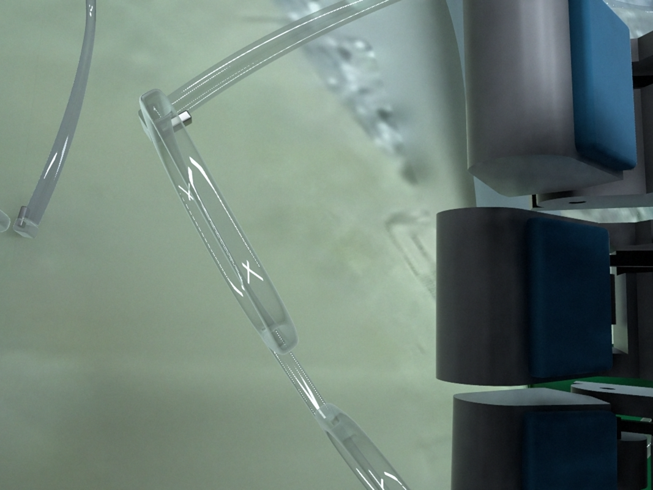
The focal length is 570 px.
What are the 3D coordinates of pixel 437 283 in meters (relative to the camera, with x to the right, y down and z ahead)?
(0.017, 0.006, 0.083)

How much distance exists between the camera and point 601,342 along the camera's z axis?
0.274ft

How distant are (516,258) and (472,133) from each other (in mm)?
18

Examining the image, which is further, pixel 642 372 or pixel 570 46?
pixel 642 372

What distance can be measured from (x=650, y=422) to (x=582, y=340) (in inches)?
1.59

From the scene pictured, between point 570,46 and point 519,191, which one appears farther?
point 519,191

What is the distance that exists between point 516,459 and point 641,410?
0.030 meters

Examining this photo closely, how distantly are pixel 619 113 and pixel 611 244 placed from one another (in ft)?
0.091

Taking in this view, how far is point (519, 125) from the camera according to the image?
0.069 metres

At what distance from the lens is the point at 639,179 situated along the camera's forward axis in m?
0.091

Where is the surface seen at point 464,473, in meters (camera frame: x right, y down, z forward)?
(0.023, 0.038, 0.094)

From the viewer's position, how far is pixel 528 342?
0.253ft

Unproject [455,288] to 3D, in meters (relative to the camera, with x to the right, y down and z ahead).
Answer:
(0.018, 0.006, 0.079)

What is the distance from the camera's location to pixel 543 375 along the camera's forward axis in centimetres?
7.5

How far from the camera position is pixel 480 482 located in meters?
0.091

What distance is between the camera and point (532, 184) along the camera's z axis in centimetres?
8.7

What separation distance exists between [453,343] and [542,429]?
0.087 ft

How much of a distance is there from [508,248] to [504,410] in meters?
0.031

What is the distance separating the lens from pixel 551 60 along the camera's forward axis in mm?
70

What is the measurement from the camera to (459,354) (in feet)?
0.253
